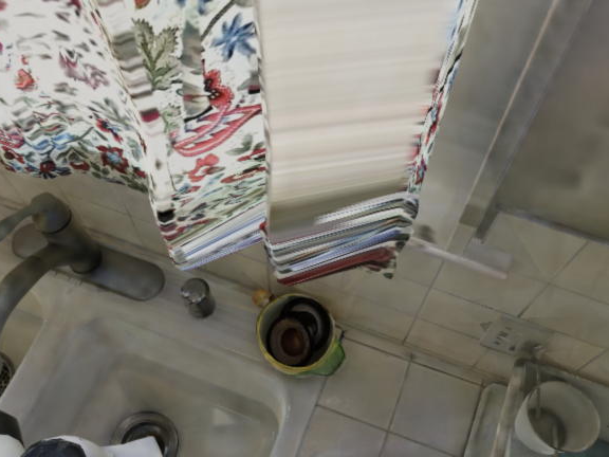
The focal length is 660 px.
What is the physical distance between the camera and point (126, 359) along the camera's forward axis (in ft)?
3.89

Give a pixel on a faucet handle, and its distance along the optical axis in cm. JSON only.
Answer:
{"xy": [42, 206], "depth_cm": 87.6}

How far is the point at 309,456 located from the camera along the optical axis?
3.054 feet

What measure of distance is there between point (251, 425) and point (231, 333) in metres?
0.23

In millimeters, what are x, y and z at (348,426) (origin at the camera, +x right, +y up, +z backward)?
(64, -287, -949)

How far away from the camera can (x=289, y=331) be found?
3.225 feet

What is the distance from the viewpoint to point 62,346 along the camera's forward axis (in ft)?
3.39

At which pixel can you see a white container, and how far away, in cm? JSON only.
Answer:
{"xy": [557, 395], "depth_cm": 88.1}

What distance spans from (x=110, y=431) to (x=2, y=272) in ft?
1.07

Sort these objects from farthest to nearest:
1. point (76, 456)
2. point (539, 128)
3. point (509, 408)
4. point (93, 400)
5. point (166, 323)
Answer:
point (93, 400) > point (166, 323) > point (509, 408) > point (76, 456) > point (539, 128)

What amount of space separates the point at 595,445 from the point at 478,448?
16.3cm

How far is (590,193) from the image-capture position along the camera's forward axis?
543mm

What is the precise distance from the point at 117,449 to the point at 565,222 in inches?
23.66

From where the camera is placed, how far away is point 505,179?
569 millimetres

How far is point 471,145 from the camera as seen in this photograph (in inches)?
20.00

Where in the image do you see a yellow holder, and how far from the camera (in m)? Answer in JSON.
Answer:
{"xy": [321, 361], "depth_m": 0.921}

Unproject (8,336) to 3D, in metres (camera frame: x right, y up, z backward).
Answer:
(-0.539, -0.198, -1.219)

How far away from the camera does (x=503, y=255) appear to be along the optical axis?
65.9 centimetres

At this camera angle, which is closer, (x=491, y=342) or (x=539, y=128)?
(x=539, y=128)

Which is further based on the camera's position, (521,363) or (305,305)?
(305,305)
